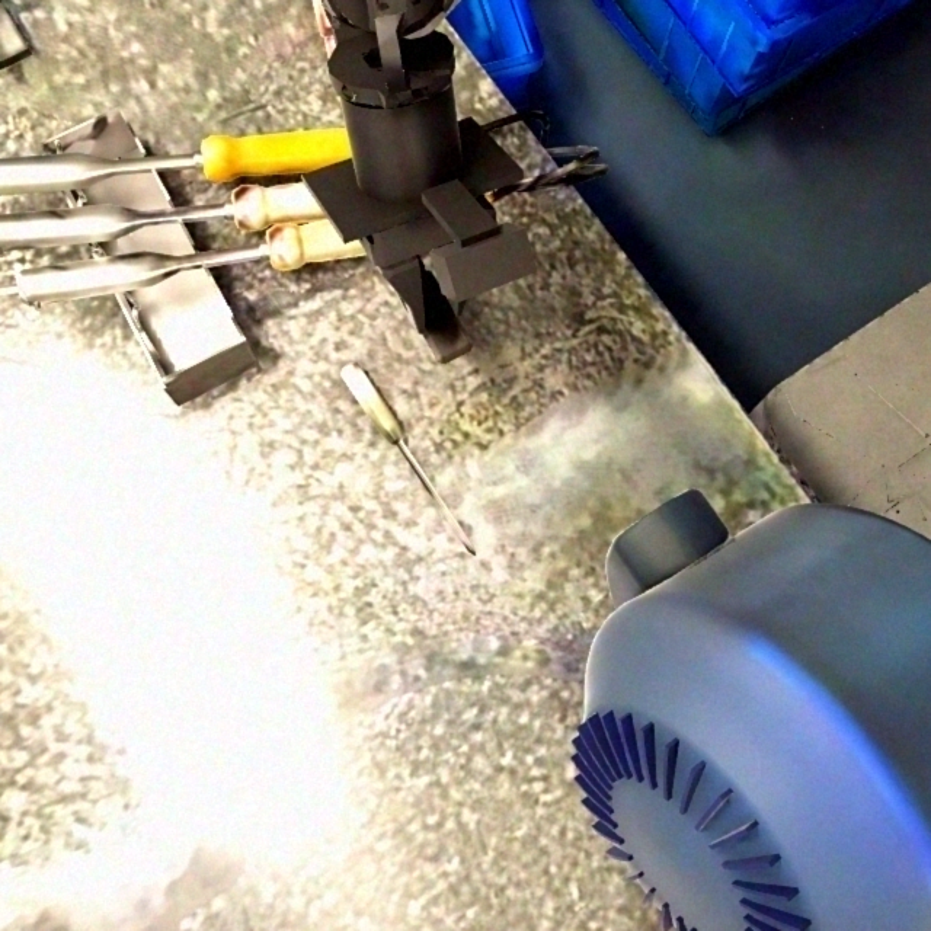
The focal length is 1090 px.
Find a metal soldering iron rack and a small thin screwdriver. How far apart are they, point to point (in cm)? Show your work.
Metal soldering iron rack: at (189, 346), depth ≈ 73.0 cm
Small thin screwdriver: at (364, 390), depth ≈ 71.1 cm
Offset in the image plane ≈ 12.3 cm
Depth offset = 73.0 − 71.1 = 1.9 cm
Total distance = √(offset in the image plane² + depth offset²) = √(12.3² + 1.9²) = 12.4 cm
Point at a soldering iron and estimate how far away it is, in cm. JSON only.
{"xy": [80, 278], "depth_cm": 67.1}
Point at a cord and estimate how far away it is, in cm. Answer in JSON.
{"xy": [592, 172], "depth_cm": 72.8}
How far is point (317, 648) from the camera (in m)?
0.69
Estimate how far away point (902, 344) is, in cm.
128.5
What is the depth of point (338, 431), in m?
0.72
